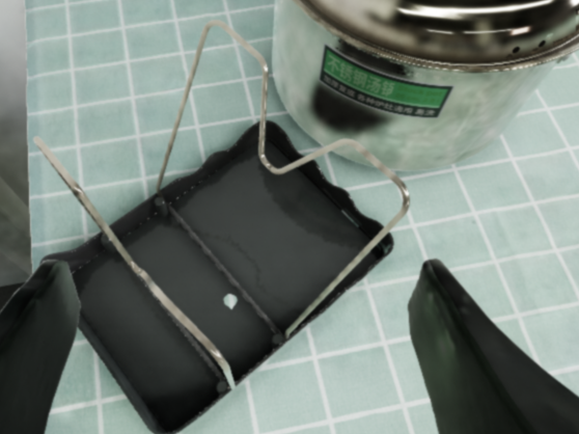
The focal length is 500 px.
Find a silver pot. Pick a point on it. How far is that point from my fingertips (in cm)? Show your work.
Where the fingertips would meet: pixel (242, 280), depth ≈ 15.0 cm
Silver pot: pixel (424, 113), depth ≈ 31.4 cm
Ahead = object depth - fingertip depth = 31.4 - 15.0 = 16.4 cm
Right of the fingertips ≈ 11.1 cm
Down from the fingertips ≈ -9.0 cm
Distance = √(ahead² + right² + down²) = √(16.4² + 11.1² + (-9.0)²) = 21.8 cm
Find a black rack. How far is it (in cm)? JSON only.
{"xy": [191, 247], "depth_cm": 35.9}
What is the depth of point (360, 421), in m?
0.314
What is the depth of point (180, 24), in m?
0.450
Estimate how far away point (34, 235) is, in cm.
36.6
